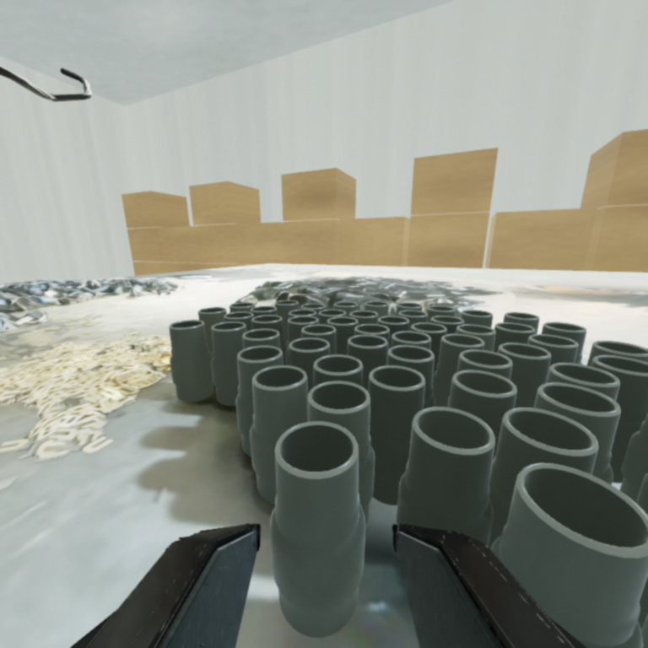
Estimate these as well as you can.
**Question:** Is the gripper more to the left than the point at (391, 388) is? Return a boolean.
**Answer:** True

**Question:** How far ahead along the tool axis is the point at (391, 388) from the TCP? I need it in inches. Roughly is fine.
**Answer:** Around 1 in.

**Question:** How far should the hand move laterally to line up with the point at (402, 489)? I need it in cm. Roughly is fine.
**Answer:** Right 2 cm.

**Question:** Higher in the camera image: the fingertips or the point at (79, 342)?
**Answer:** The point at (79, 342).

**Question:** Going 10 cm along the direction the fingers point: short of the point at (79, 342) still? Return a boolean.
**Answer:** True

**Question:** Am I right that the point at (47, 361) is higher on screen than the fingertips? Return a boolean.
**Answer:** True.

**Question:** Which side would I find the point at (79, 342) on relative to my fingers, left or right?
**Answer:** Left.

